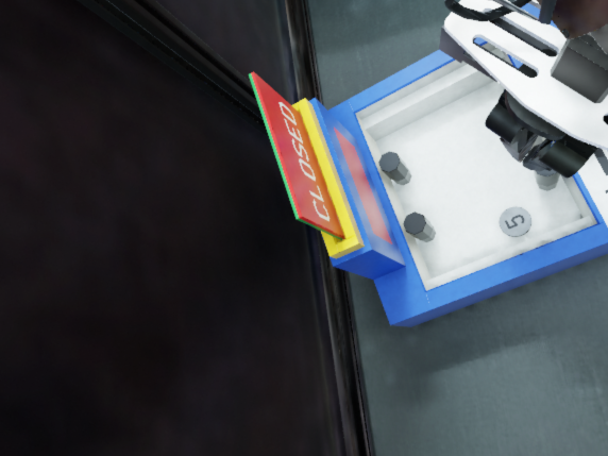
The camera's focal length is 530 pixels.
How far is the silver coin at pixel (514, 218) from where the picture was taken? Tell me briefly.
The camera is 0.449 meters from the silver coin at pixel (514, 218).
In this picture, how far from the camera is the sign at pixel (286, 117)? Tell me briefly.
Around 0.345 meters.
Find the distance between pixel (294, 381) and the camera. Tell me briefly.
Looks like 0.424 meters.
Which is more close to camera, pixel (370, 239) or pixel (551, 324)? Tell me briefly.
Pixel (370, 239), by the look of it.
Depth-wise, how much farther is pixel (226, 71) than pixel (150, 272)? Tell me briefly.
It's 0.098 meters deeper.
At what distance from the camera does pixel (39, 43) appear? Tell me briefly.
Maybe 0.259 meters.
